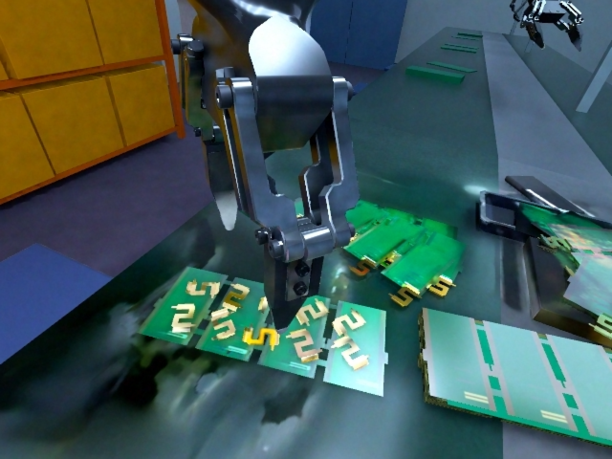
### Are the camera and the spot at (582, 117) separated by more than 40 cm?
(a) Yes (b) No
(a)

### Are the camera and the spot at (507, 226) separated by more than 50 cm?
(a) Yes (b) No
(b)

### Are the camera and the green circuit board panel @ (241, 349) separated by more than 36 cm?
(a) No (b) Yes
(a)

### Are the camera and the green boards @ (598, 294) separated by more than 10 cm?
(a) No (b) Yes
(b)

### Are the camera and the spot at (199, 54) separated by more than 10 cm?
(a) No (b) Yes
(b)

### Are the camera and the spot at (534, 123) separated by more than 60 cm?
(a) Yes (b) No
(a)

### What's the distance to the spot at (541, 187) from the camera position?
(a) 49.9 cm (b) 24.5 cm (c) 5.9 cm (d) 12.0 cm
(a)

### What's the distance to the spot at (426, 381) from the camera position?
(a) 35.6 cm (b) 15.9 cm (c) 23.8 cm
(c)

